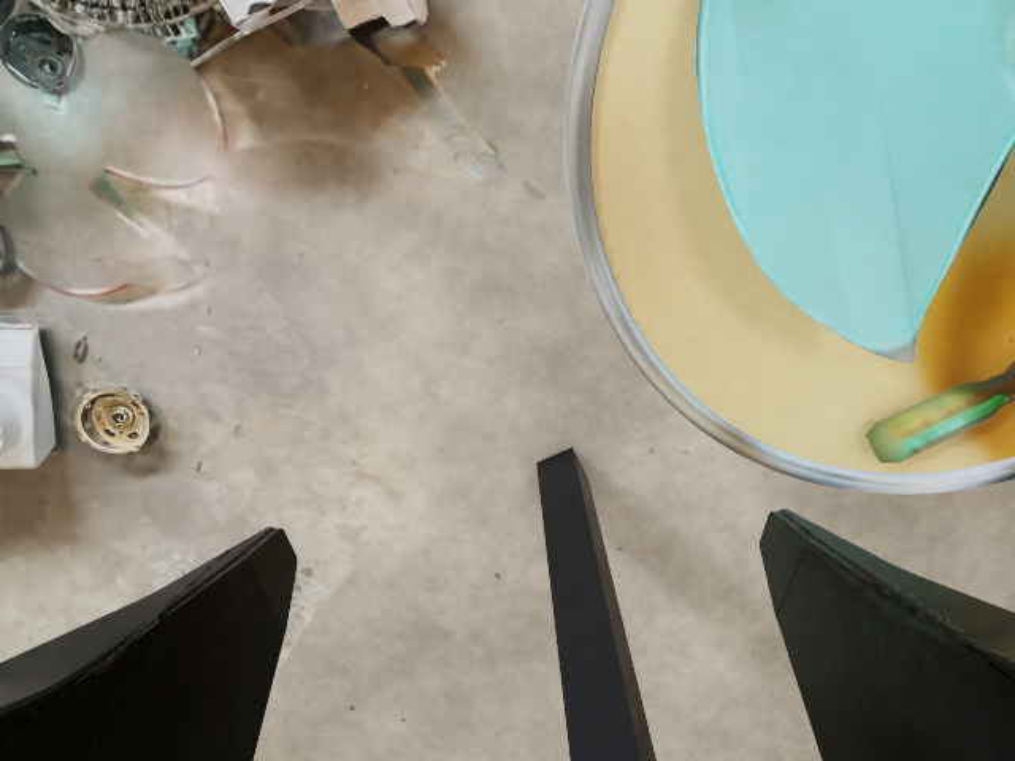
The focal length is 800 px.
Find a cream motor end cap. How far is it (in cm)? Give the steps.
Location: (121, 424)
Endpoints: (74, 421), (148, 421)
Span in the image = 148 - 74 = 74 px
Real span: about 8.8 cm
Distance from the camera = focal length * real span / span in the image = 800 * 8.8 / 74 = 95.1 cm
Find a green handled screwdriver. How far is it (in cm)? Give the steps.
Location: (977, 403)
Endpoints: (937, 395), (955, 435)
Span in the image = sqrt((955 - 937)^2 + (435 - 395)^2) = 44 px
Real span: about 2.2 cm
Distance from the camera = focal length * real span / span in the image = 800 * 2.2 / 44 = 40.0 cm
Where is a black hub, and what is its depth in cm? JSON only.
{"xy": [30, 43], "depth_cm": 85.7}
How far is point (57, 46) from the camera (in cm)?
86.0
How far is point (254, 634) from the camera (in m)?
0.130
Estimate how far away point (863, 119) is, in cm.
32.9
